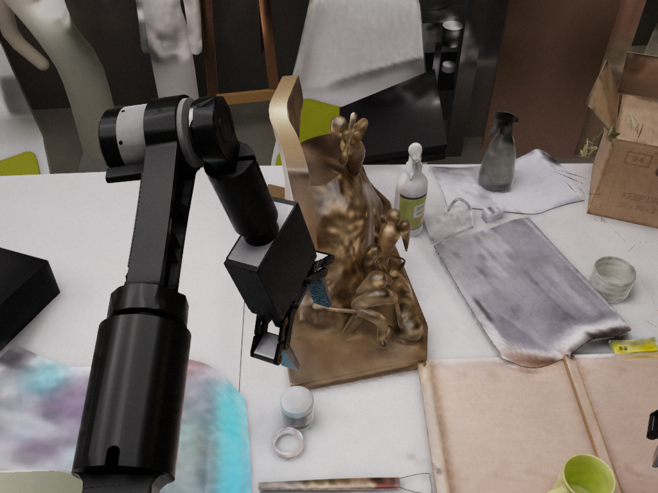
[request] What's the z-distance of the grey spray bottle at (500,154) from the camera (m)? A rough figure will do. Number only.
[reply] 1.6
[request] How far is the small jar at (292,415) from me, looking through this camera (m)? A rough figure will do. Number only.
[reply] 1.2
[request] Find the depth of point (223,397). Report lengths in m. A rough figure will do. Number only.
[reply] 1.3
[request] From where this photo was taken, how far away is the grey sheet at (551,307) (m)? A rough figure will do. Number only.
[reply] 1.4
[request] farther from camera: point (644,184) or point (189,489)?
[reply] point (644,184)
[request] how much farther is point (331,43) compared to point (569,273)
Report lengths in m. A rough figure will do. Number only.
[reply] 0.9
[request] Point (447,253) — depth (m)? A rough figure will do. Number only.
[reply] 1.5
